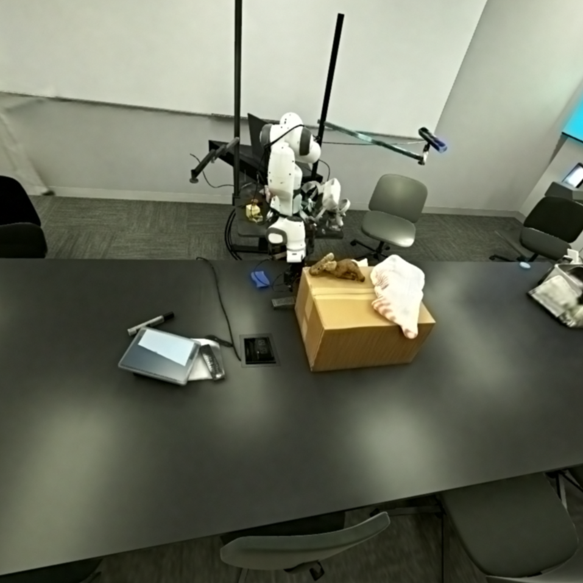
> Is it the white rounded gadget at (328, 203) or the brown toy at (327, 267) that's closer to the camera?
brown toy
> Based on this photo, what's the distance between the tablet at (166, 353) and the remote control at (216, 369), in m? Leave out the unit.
0.19
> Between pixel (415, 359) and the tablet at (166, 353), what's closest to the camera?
tablet at (166, 353)
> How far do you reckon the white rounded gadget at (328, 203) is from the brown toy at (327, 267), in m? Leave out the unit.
0.57
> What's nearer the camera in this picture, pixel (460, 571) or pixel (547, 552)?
pixel (547, 552)
